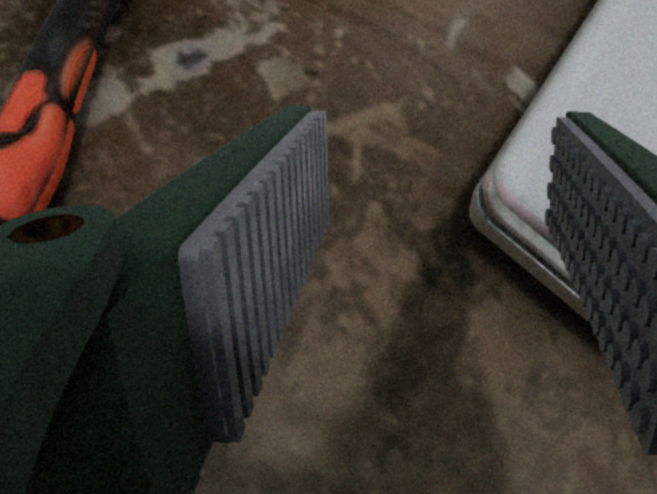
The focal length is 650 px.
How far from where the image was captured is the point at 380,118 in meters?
0.180

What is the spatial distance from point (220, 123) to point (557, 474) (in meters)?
0.127

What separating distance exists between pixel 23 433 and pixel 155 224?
35mm

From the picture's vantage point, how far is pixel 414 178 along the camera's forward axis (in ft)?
0.577

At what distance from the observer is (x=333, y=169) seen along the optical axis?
170 millimetres

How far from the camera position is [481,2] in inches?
8.29

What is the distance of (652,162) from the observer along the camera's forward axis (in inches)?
3.03

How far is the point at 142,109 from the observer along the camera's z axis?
16.0 cm

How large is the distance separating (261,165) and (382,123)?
103 mm

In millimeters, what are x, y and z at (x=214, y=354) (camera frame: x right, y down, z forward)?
(-11, 10, 61)

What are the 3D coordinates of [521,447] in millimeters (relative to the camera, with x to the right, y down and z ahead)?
(49, 52, 157)

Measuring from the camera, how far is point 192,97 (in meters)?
0.165

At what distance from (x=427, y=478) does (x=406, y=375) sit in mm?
26

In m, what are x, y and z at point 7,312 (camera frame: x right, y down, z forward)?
(-0.018, 0.003, 0.034)

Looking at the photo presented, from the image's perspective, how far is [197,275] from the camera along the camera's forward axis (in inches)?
2.24

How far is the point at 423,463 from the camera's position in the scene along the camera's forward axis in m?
0.148

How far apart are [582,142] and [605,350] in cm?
3.4
